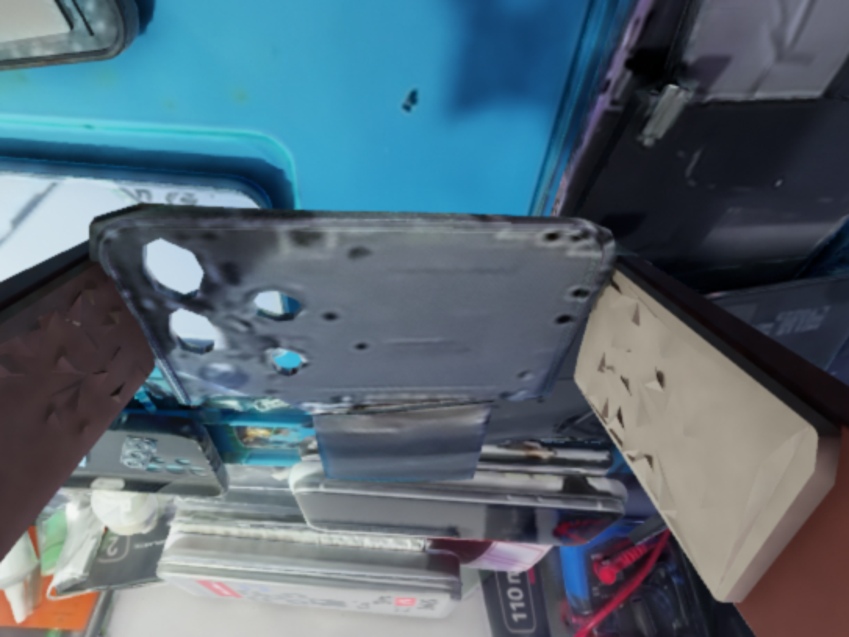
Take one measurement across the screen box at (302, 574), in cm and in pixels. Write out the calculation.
Real size ≈ 18.8 cm
Opposite edges: (157, 563), (461, 587)
Size in the image = sqrt((461 - 157)^2 + (587 - 563)^2) = 305 px
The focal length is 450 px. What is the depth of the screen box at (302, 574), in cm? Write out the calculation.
Depth = focal length * real size / size in the image = 450 * 18.8 / 305 = 27.7 cm
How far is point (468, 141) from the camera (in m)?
0.112
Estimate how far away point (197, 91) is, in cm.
10.5
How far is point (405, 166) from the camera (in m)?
0.118
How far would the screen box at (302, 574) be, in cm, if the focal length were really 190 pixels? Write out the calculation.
Depth = focal length * real size / size in the image = 190 * 18.8 / 305 = 11.7 cm
